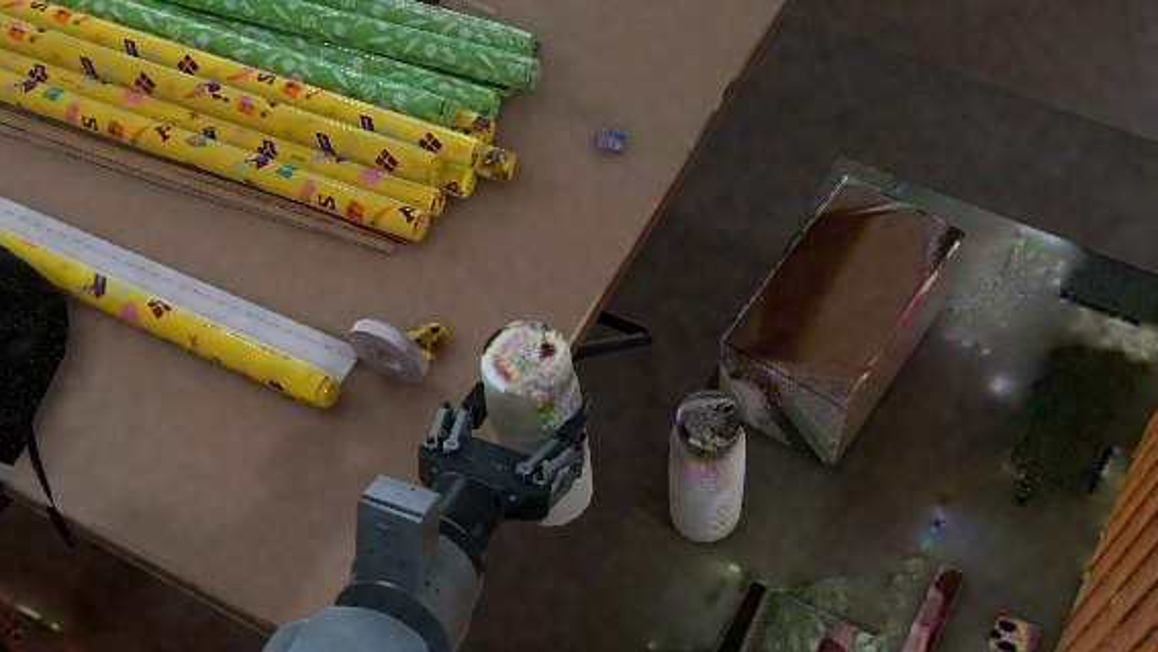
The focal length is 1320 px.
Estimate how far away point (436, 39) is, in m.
1.252
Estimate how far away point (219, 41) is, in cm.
126.8
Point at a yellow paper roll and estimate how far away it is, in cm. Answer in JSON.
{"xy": [211, 321], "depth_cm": 114.1}
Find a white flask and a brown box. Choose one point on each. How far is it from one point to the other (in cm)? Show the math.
White flask: pixel (527, 409), depth ~ 87.5 cm
Brown box: pixel (815, 391), depth ~ 123.9 cm
Difference across the image ~ 24.6 cm
Depth difference = 123.9 - 87.5 = 36.4 cm
Straight-line distance = sqrt(difference across the image**2 + depth difference**2) = sqrt(24.6**2 + 36.4**2) = 43.9 cm
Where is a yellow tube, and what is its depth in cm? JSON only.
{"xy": [225, 74], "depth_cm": 124.6}
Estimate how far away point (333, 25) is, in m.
1.271
